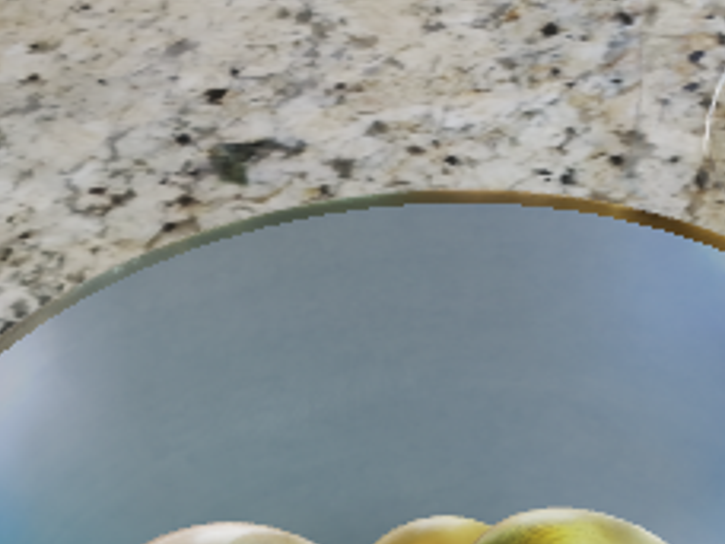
Less than 80 cm from the camera: is that where point 284,116 is?
(A) Yes
(B) No

(B)

Quick one: point 278,536 nearer the lens than point 523,138?
(A) No
(B) Yes

(B)

What's the range from the camera to point 516,7?
(A) 310.5 cm
(B) 116.2 cm
(C) 190.0 cm
(D) 71.1 cm

(B)

